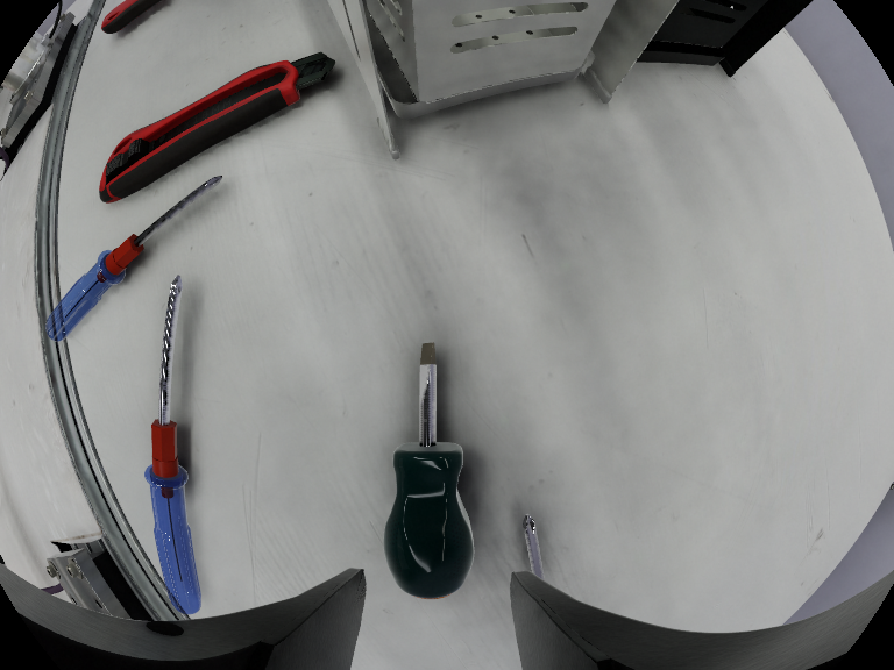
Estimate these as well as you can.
> Where is the green stubby screwdriver at (411, 542) left-right relative to the gripper fingers, and how far? Answer in inches. Number only. Count right as positive.
-0.3
> Where is pixel (530, 344) left-right relative to the gripper fingers, and how far? Answer in inches. Number only. Count right as positive.
+1.5
> What's the range from the camera to the green stubby screwdriver at (411, 542)? Answer in inches. Number only.
4.1
> Is it an upward or downward move in the gripper's image to point at pixel (431, 453)?
up
> How distant is pixel (452, 429) from the gripper fingertips? Answer in inches. Number only.
2.3
> Gripper-frame vertical error to pixel (530, 344)? Answer in inches. Number only. Use signs: + is down.
-2.0
